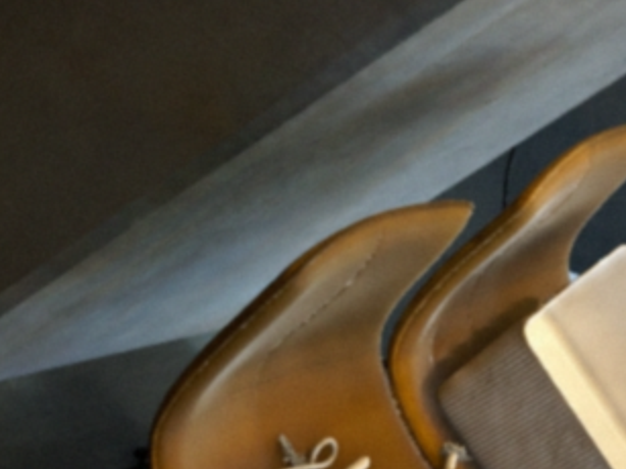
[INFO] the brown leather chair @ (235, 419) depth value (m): 4.33
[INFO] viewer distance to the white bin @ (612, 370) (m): 4.77
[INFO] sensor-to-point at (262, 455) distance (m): 4.37
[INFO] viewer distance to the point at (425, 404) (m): 4.55
